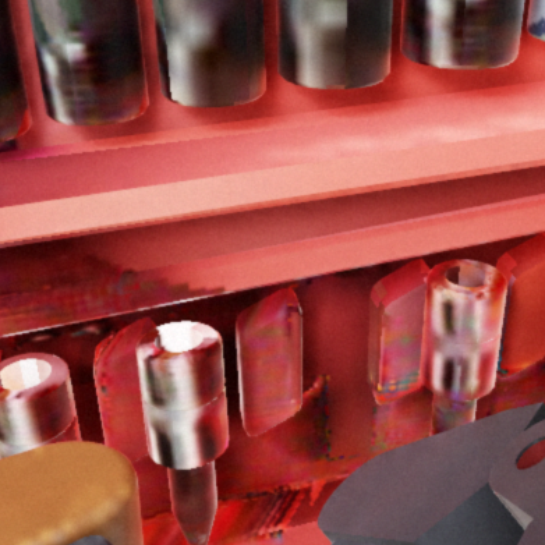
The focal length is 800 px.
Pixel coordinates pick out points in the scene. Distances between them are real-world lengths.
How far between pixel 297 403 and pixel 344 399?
0.039 ft

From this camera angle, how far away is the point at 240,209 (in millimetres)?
95

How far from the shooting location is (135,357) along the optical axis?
4.63 inches

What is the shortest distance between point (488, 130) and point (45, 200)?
52 millimetres

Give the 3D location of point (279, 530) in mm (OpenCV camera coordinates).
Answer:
(1, 43, 136)

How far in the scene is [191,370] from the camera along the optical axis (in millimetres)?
110

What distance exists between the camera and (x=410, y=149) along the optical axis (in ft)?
0.306

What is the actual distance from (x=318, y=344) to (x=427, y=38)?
54 mm

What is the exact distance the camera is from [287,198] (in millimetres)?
94

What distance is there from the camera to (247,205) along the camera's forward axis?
94mm

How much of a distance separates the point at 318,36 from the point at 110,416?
6.4cm

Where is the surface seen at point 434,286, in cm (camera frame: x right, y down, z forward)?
(2.4, 0.2, 11.5)

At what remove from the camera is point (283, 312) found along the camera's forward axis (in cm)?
11.8

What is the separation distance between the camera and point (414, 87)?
0.335 ft
